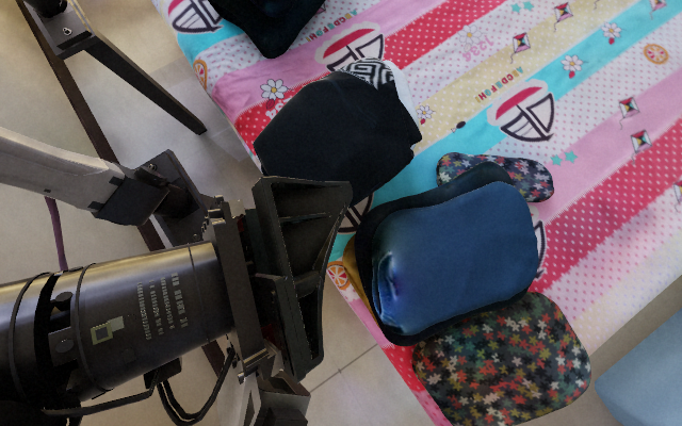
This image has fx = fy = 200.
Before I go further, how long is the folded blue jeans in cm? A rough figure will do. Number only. 29
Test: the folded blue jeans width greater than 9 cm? yes
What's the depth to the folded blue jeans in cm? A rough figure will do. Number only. 33
